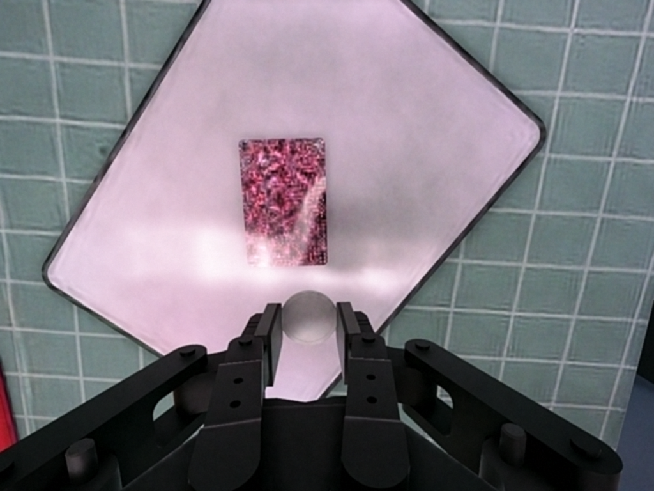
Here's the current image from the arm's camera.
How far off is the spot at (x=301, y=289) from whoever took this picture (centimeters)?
The camera is 22.7 cm from the spot at (x=301, y=289).
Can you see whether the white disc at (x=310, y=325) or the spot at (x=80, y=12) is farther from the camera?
The spot at (x=80, y=12) is more distant.
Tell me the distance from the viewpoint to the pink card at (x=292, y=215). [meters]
Estimated at 0.213 m.
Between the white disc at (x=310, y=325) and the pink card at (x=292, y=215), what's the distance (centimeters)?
About 8.6 cm, straight-line.
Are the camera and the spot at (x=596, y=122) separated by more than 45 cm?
no
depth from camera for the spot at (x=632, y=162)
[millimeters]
The spot at (x=632, y=162) sits about 215 mm away.
